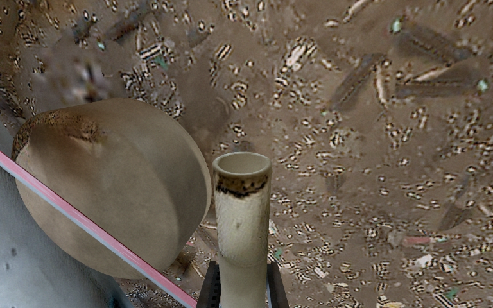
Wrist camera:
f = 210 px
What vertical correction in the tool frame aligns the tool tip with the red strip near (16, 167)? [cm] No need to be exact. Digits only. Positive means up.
+5
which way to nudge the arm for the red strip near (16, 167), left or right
left
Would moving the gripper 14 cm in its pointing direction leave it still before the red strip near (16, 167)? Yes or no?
No.
